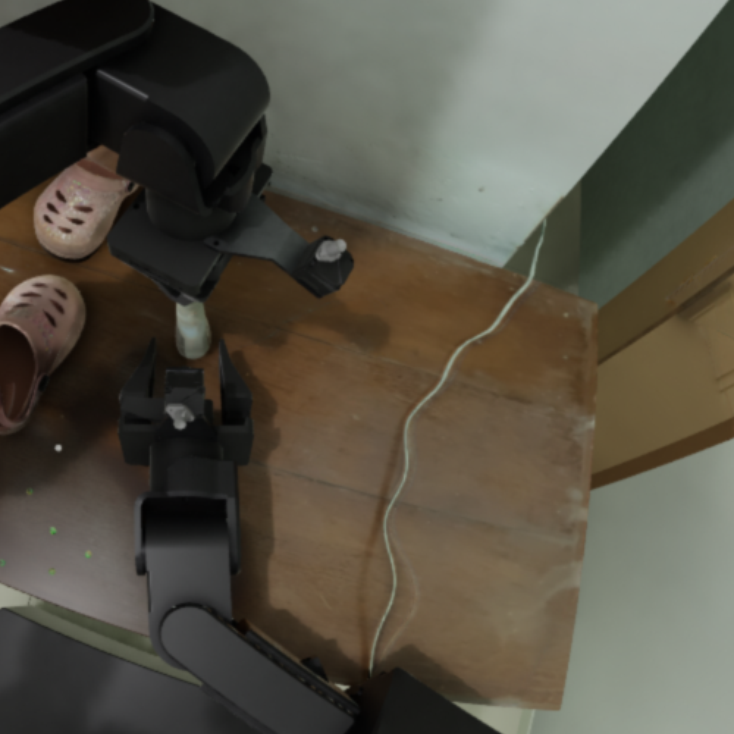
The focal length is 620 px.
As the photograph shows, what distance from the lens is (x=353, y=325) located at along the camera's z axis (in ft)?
2.029

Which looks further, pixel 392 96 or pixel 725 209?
pixel 725 209

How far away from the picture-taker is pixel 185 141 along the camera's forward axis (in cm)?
26.5

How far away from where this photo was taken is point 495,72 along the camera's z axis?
1.564 feet

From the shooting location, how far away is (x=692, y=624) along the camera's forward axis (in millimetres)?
966

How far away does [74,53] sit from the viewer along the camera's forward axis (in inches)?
8.94

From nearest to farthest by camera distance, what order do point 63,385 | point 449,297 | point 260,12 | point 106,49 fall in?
point 106,49, point 260,12, point 63,385, point 449,297

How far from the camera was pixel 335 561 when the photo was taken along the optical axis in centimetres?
53.3

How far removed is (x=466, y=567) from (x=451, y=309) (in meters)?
0.268

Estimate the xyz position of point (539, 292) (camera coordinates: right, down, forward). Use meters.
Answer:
(0.200, -0.084, 0.695)

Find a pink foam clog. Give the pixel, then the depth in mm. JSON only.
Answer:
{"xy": [9, 379], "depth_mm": 493}

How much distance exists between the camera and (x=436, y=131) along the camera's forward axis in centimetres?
55.6

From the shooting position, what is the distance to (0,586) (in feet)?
3.830

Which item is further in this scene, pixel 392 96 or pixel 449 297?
pixel 449 297

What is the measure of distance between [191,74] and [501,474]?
474 millimetres

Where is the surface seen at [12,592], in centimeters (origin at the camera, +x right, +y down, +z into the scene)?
(-78.0, 52.1, 117.1)

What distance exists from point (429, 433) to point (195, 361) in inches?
9.16

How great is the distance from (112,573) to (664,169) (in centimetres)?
161.9
